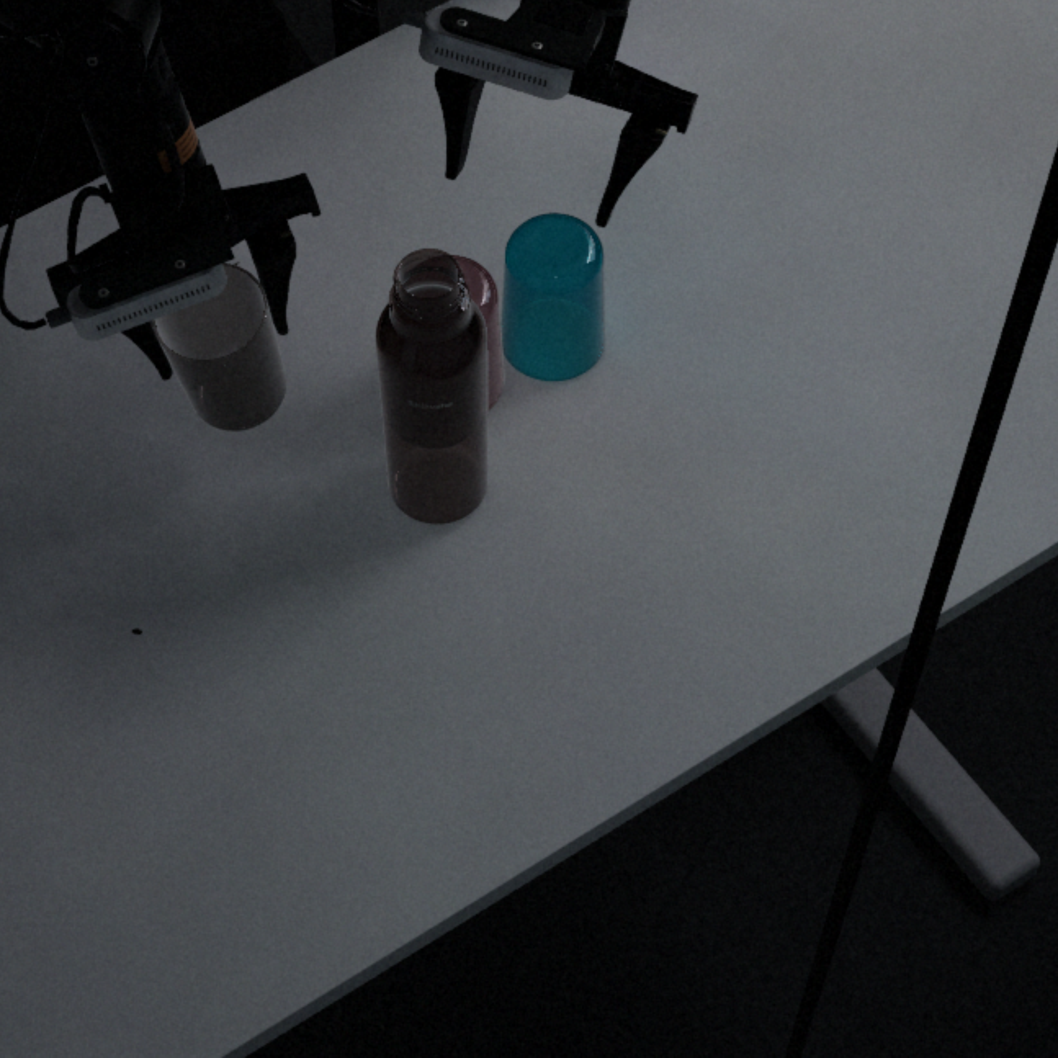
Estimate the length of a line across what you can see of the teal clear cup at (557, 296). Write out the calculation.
Real span: about 6.6 cm
Edges: (502, 296), (605, 296)
Apparent span = 605 - 502 = 103 px
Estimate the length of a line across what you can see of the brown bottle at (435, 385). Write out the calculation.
Real span: about 6.4 cm
Edges: (379, 387), (486, 385)
Apparent span = sqrt((486 - 379)^2 + (387 - 385)^2) = 107 px
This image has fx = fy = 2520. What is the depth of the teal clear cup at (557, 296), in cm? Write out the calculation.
Distance = focal length * real span / apparent span = 2520 * 6.6 / 103 = 161.5 cm
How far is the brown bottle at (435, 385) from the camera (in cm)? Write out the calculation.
Distance = focal length * real span / apparent span = 2520 * 6.4 / 107 = 150.7 cm
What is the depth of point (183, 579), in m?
1.585
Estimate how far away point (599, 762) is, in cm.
149.6
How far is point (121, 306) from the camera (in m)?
1.391
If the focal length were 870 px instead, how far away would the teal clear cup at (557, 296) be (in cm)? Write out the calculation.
Distance = focal length * real span / apparent span = 870 * 6.6 / 103 = 55.7 cm
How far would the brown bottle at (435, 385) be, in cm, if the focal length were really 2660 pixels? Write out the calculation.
Distance = focal length * real span / apparent span = 2660 * 6.4 / 107 = 159.1 cm
